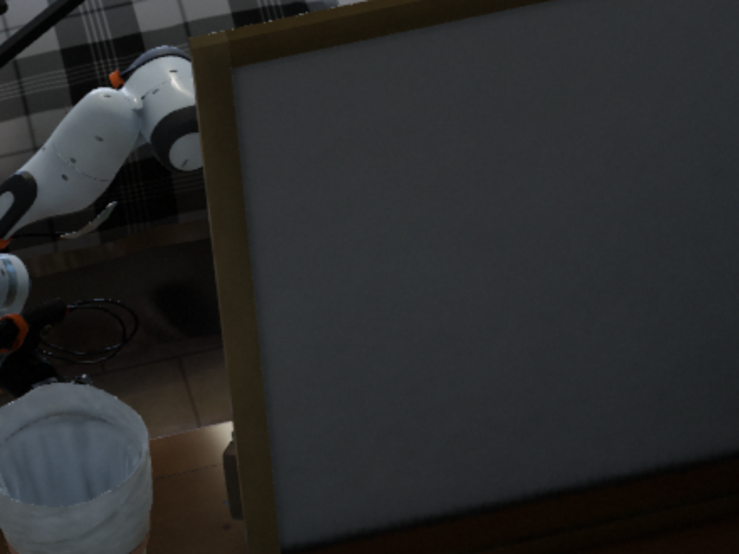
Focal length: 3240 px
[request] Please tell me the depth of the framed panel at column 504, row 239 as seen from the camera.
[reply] Depth: 4.04 m.
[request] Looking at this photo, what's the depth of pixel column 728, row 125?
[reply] About 4.00 m from the camera.
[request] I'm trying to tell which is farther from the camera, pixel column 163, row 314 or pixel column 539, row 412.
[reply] pixel column 163, row 314
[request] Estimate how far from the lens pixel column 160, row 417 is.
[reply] Approximately 6.02 m.
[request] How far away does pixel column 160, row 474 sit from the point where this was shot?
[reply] About 4.69 m from the camera.
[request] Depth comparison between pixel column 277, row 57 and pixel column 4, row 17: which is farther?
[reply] The more distant is pixel column 4, row 17.
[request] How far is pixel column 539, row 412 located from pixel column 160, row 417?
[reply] Straight line: 1.83 m.
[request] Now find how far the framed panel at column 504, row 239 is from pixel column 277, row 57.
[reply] Roughly 0.47 m.
